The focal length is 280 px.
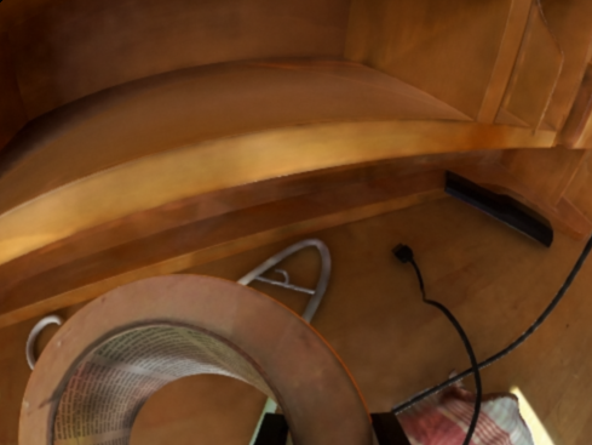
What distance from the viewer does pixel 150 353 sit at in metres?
0.08

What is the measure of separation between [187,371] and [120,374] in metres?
0.03

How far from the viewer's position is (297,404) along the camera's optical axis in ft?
0.19

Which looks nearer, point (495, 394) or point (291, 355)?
point (291, 355)

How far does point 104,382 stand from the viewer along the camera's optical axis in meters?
0.07

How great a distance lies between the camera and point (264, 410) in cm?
14.7

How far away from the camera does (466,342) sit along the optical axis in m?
0.12

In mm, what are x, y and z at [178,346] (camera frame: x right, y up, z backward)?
(-43, -43, -86)

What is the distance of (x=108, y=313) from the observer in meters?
0.08

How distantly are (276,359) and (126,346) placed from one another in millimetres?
54

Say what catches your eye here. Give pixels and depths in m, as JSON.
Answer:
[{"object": "desk drawer", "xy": [590, 109], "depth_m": 0.124}, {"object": "tape roll", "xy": [88, 404], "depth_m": 0.064}, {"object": "black cable", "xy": [408, 256], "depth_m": 0.234}]

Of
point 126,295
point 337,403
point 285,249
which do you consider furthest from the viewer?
point 285,249

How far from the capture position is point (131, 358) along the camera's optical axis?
3.15 inches

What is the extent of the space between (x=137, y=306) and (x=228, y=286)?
3.3 centimetres

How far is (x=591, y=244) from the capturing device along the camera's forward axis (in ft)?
0.23

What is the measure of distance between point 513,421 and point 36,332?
0.39 m

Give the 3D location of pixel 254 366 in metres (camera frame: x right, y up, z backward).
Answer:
(-0.012, -0.038, -0.067)
